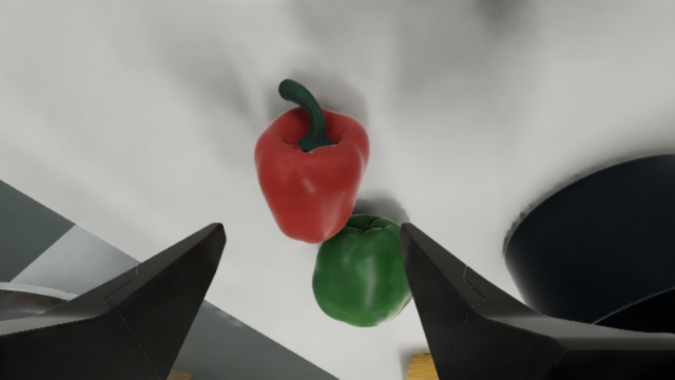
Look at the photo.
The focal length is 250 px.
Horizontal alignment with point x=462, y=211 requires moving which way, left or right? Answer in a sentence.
To line up with point x=462, y=211, the gripper must shift right.
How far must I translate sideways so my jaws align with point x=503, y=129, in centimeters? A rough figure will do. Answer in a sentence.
The lateral move that lines the hand up with point x=503, y=129 is 12 cm to the right.
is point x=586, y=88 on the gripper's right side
yes
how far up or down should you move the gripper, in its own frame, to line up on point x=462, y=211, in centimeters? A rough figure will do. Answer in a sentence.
The up/down move of the end effector in its own frame that lines it up with point x=462, y=211 is 4 cm down.
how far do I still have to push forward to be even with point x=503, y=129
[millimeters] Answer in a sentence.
Counting only the direction the gripper points, point x=503, y=129 is ahead of the jaw tips by 71 mm.
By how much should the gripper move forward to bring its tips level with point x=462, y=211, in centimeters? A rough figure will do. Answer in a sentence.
Along the gripper's pointing direction, point x=462, y=211 lies ahead of the fingertips by 8 cm.
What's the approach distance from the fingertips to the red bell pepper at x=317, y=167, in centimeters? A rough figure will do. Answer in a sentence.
Along where the gripper points, the separation between its tips and the red bell pepper at x=317, y=167 is 1 cm.
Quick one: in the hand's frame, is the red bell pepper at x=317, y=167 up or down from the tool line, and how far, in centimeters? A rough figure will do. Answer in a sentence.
For the arm to point straight at the red bell pepper at x=317, y=167, its up/down shift in gripper coordinates is 3 cm up.
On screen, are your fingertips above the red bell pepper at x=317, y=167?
No.
